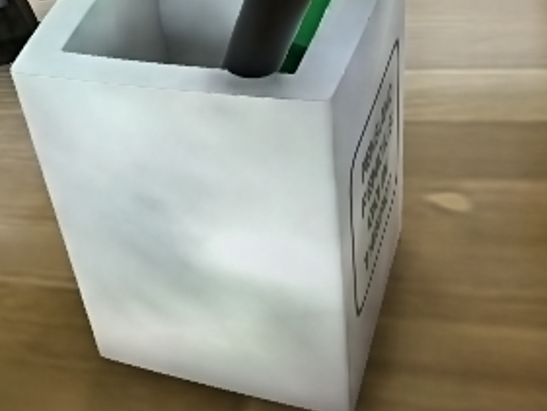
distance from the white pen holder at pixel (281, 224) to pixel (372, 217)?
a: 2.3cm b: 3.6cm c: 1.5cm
b
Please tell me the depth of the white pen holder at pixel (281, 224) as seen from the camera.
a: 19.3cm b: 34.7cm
a
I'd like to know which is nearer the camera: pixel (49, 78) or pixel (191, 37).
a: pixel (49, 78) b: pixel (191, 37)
a
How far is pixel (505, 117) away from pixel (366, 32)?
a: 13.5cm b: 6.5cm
a
